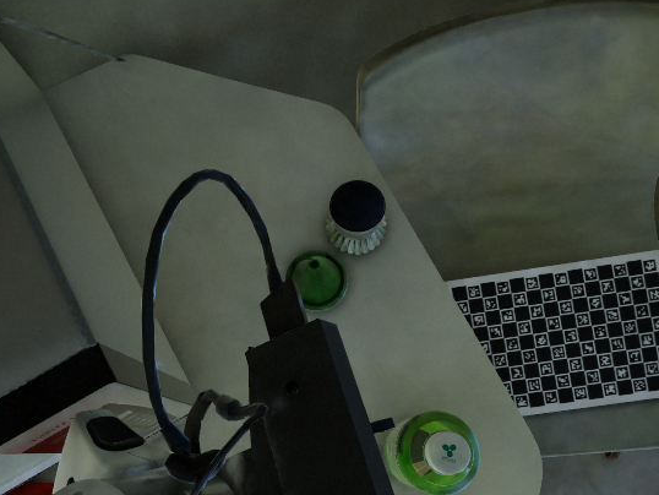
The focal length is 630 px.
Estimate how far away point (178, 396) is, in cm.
56.9
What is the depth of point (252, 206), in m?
0.270
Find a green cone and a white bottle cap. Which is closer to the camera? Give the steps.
Green cone: pixel (321, 294), depth ≈ 68.4 cm
White bottle cap: pixel (440, 453), depth ≈ 45.3 cm
Comparison: 45.3 < 68.4
Closer: white bottle cap
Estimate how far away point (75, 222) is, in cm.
55.4
